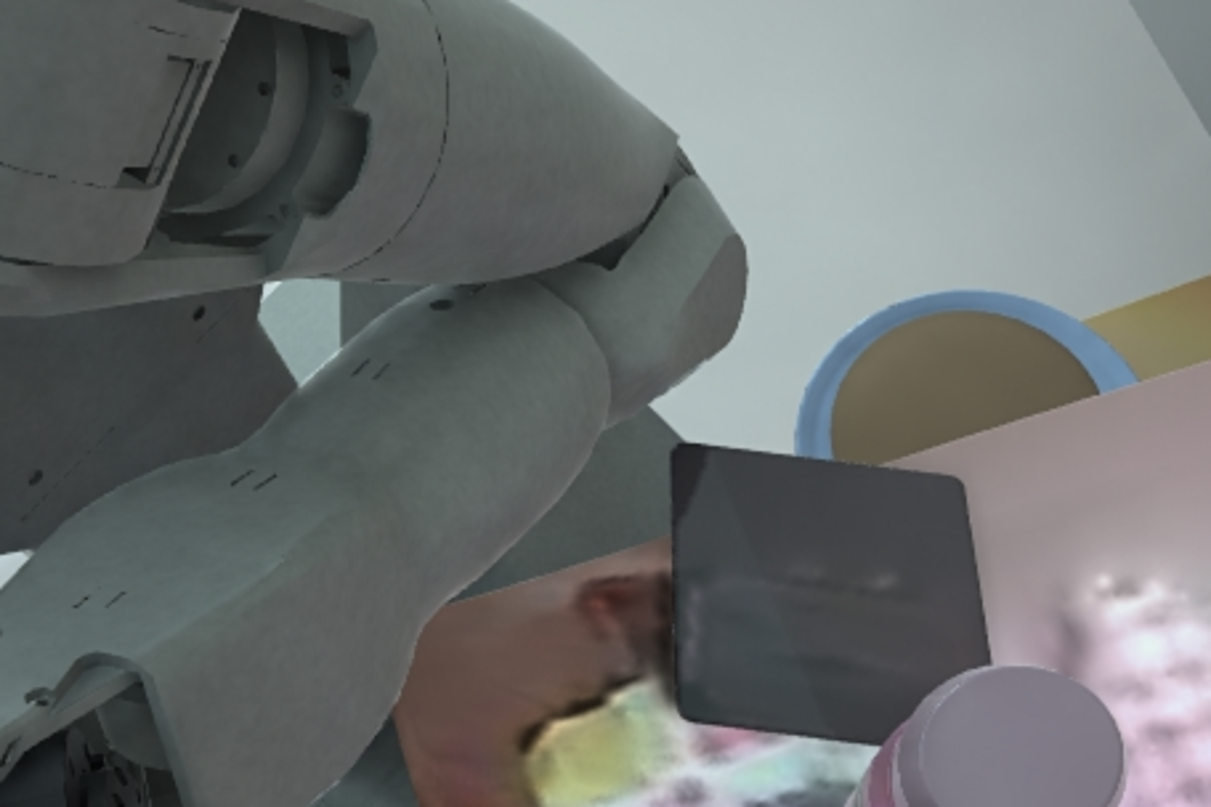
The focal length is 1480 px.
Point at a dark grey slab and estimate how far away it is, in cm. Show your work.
Location: (843, 601)
Opposite edges: (671, 580), (984, 619)
Apparent size = sqrt((984 - 671)^2 + (619 - 580)^2) = 315 px
True size ≈ 15.7 cm
Depth = focal length * true size / apparent size = 1480 * 15.7 / 315 = 73.8 cm
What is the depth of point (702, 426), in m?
1.660
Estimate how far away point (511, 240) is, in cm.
54.3
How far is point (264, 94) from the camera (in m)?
0.413
